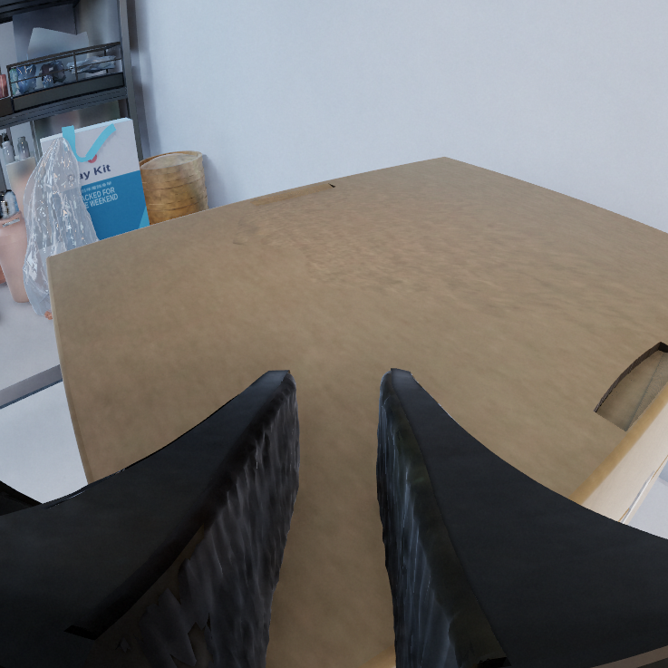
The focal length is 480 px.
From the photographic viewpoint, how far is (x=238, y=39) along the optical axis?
748 millimetres

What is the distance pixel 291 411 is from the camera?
0.080m

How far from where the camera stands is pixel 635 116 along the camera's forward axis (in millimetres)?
317

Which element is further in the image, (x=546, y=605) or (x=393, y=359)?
(x=393, y=359)

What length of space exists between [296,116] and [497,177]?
0.457 m

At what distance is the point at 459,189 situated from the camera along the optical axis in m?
0.322

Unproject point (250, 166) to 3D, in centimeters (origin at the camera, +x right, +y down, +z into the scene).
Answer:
(-16.6, -32.4, 88.4)

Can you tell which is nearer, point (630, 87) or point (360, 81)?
point (630, 87)

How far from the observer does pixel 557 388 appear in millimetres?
149

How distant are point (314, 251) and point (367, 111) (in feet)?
1.367

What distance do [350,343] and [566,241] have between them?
153 mm

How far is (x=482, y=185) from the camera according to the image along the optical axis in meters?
0.331

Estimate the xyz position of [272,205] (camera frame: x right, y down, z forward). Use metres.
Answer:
(-0.041, -0.084, 0.305)

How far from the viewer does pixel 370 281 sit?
8.48 inches

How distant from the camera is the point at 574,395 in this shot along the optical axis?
0.146 m

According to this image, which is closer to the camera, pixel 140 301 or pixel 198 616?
pixel 198 616

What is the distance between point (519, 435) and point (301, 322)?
9.5 centimetres

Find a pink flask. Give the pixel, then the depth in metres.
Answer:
(10, 241), 0.713 metres
